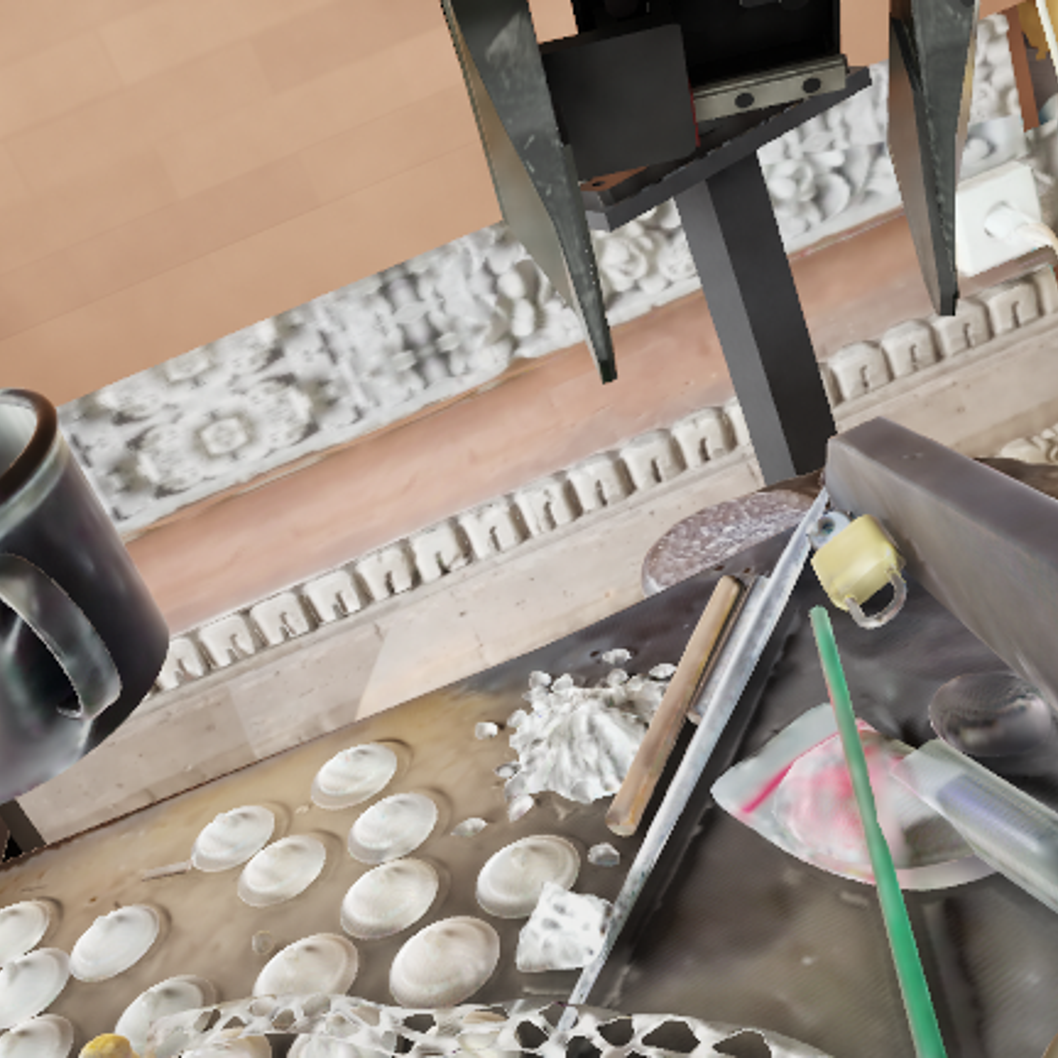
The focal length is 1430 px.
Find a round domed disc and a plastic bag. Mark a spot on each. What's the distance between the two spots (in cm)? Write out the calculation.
Round domed disc: pixel (456, 961), depth ≈ 34.5 cm
Plastic bag: pixel (770, 794), depth ≈ 36.2 cm
Difference in the image plane ≈ 8.7 cm
Depth difference = 36.2 − 34.5 = 1.7 cm
Straight-line distance = √(difference in the image plane² + depth difference²) = √(8.7² + 1.7²) = 8.9 cm
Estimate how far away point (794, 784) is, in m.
0.351
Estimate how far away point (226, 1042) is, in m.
0.349
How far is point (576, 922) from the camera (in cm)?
33.9
